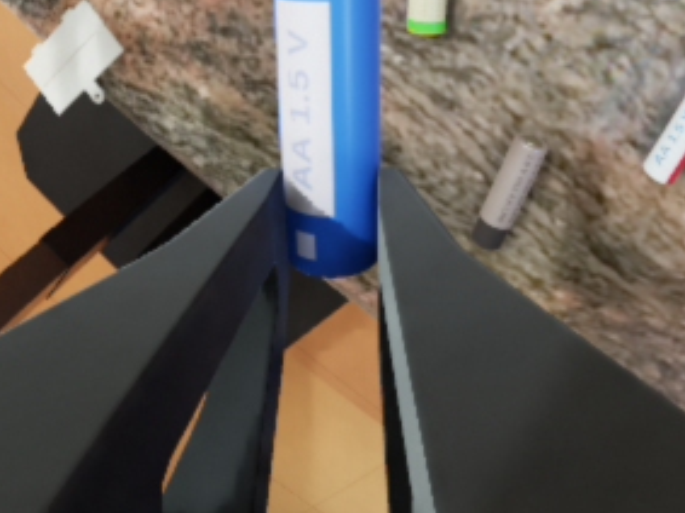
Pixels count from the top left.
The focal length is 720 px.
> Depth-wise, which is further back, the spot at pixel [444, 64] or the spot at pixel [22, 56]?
spot at pixel [22, 56]
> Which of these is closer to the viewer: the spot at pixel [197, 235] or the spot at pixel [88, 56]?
spot at pixel [197, 235]
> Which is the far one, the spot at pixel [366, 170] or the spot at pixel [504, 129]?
spot at pixel [504, 129]
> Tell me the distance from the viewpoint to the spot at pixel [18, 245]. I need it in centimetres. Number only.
171.0
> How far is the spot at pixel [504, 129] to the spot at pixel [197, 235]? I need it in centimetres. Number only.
22.2
